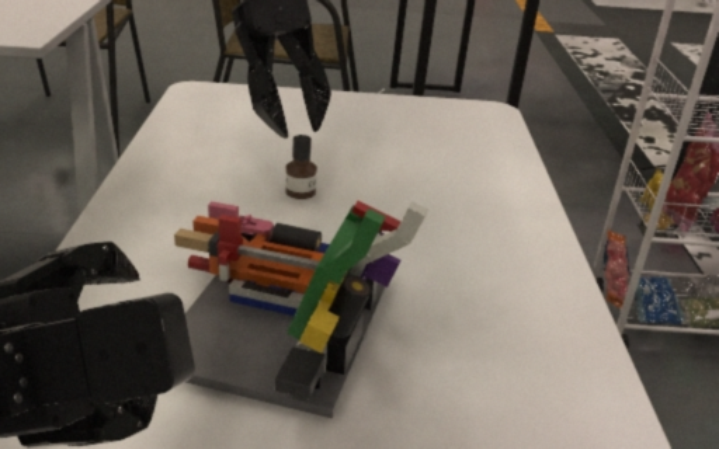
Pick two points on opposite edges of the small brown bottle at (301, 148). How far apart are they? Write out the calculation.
Physical size ~ 3.3 cm
Edges: (301, 134), (301, 161)
Size in the image = 161 - 134 = 27 px
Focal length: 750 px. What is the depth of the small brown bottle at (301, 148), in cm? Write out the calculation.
Distance = focal length * physical size / size in the image = 750 * 3.3 / 27 = 91.7 cm
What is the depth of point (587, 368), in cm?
70.5
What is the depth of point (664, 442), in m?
0.628
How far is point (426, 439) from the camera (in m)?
0.614
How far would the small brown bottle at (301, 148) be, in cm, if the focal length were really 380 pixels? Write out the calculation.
Distance = focal length * physical size / size in the image = 380 * 3.3 / 27 = 46.4 cm
